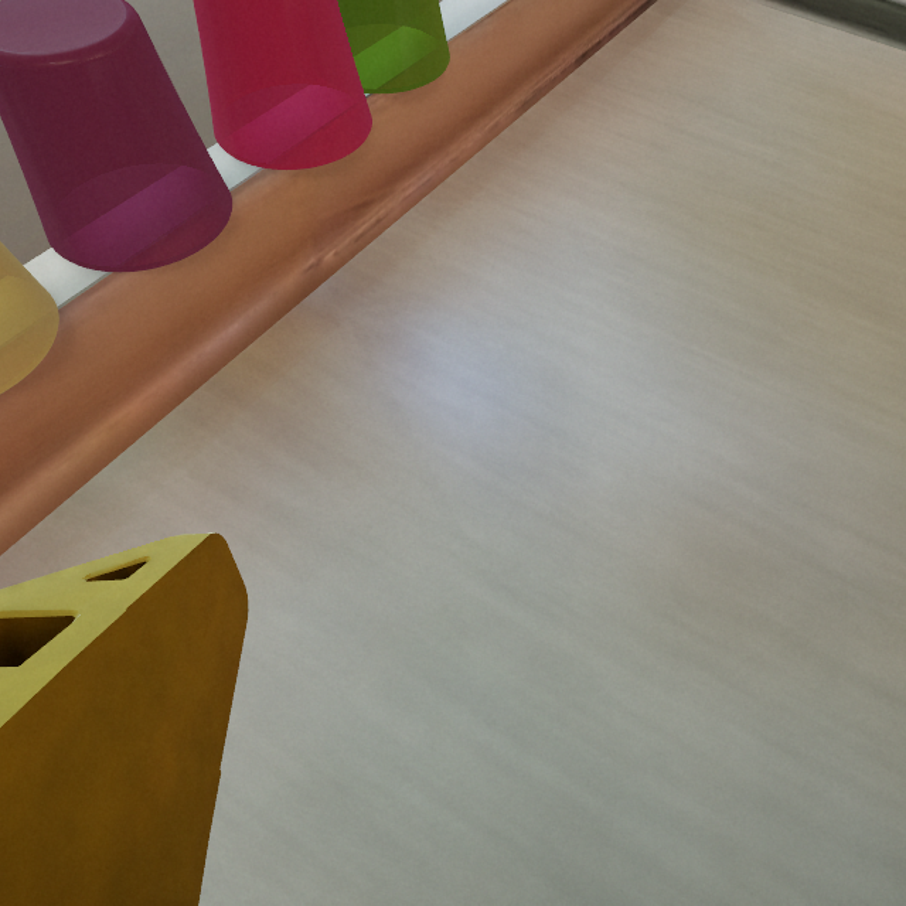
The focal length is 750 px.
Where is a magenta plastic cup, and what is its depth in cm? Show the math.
Location: (314, 115)
Edges: (208, 91), (356, 67)
Span in pixels = sqrt((356 - 208)**2 + (91 - 67)**2) = 150 px
True span ~ 6.8 cm
Distance = focal length * true span / span in pixels = 750 * 6.8 / 150 = 34.0 cm
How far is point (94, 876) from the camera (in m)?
0.07
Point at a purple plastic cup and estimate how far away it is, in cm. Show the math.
Location: (128, 119)
Edges: (17, 159), (178, 95)
Span in pixels = sqrt((178 - 17)**2 + (159 - 95)**2) = 173 px
True span ~ 6.4 cm
Distance = focal length * true span / span in pixels = 750 * 6.4 / 173 = 27.7 cm
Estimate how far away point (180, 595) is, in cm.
8.3
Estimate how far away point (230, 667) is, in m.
0.09
